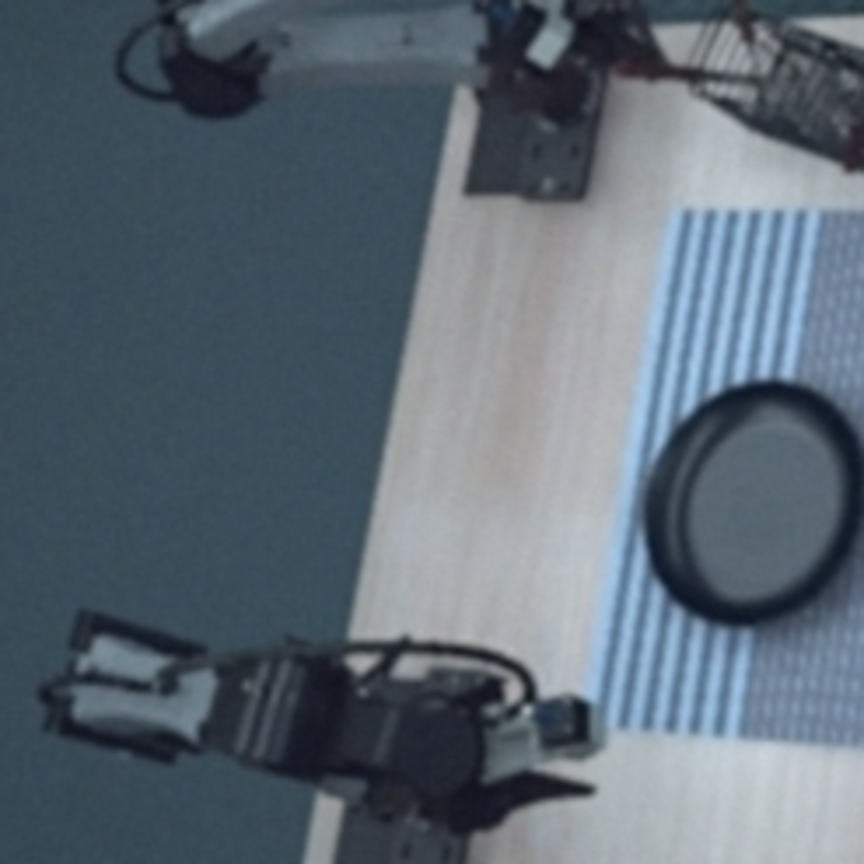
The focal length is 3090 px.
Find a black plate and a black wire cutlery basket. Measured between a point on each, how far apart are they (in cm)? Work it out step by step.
Black plate: pixel (760, 494), depth ≈ 254.8 cm
Black wire cutlery basket: pixel (785, 134), depth ≈ 258.5 cm
Offset across the image ≈ 29.8 cm
Depth offset = 258.5 − 254.8 = 3.7 cm
Total distance = √(offset across the image² + depth offset²) = √(29.8² + 3.7²) = 30.0 cm
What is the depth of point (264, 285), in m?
3.767
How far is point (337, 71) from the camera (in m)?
2.644
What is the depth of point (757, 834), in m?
2.453
